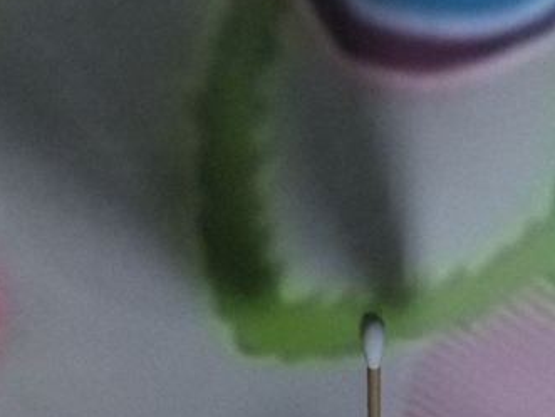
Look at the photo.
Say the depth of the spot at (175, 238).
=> 8.8 centimeters.
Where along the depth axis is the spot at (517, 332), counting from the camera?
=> 8.6 centimeters.
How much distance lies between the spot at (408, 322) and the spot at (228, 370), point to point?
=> 3.2 centimeters.
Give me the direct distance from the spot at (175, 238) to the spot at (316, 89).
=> 3.2 centimeters.
